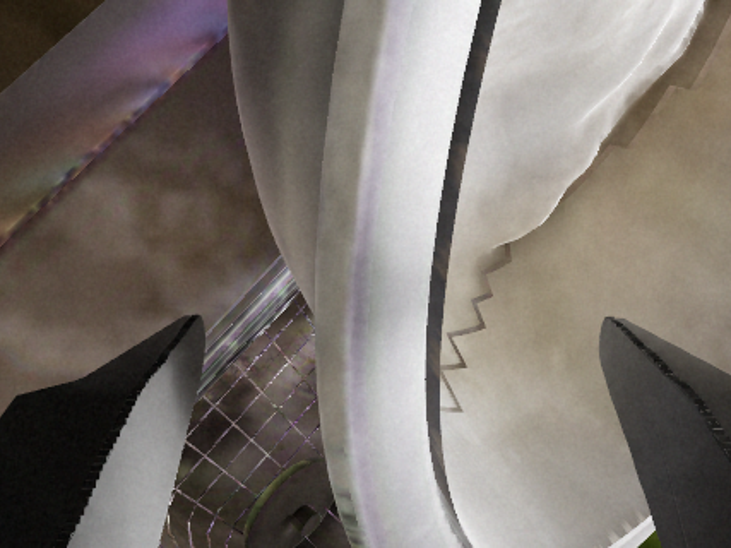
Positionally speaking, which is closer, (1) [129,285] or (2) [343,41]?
(2) [343,41]

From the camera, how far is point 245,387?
585mm

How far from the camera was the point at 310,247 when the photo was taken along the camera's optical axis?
15.3 cm

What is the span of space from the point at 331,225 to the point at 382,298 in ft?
0.043

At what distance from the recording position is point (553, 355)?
31.4cm

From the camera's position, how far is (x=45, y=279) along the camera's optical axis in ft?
0.670

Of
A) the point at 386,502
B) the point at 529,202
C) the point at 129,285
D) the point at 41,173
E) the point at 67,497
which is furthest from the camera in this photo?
the point at 529,202

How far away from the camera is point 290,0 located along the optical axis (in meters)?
0.131

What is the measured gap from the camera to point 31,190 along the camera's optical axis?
0.648 feet

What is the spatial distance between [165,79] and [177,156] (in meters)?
0.020

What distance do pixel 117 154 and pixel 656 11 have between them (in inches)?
6.90

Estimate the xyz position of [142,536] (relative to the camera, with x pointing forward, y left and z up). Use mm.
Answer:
(90, 24, -28)

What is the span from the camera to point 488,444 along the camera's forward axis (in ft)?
0.835

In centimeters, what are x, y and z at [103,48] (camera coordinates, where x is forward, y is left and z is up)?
(21.8, 6.7, 5.8)

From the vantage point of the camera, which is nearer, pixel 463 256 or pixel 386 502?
pixel 386 502

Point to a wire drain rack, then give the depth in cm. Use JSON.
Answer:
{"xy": [293, 293], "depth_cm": 30.1}

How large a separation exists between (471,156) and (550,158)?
3.6 centimetres

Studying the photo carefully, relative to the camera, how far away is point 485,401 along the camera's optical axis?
10.82 inches
